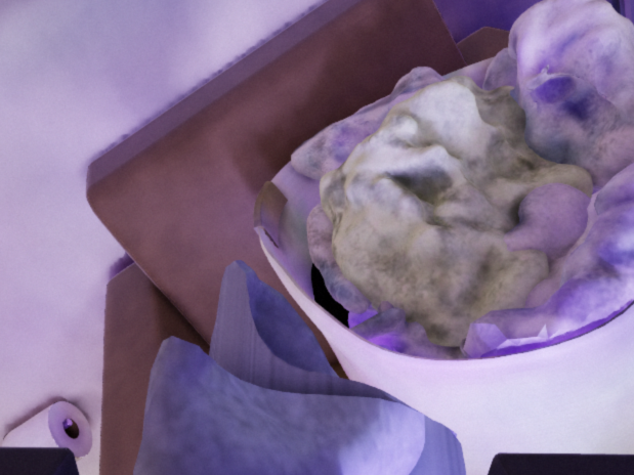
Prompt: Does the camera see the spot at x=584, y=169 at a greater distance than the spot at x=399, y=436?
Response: yes

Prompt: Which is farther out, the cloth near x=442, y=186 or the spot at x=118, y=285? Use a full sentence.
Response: Of the cloth near x=442, y=186 and the spot at x=118, y=285, the one with the larger depth is the spot at x=118, y=285.

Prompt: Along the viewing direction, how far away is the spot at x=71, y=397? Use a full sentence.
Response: The z-distance from the camera to the spot at x=71, y=397 is 99.6 centimetres.

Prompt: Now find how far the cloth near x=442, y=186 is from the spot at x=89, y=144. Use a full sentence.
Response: The actual distance between the spot at x=89, y=144 and the cloth near x=442, y=186 is close to 58.4 centimetres.

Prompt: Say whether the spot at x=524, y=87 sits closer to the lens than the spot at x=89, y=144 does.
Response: yes

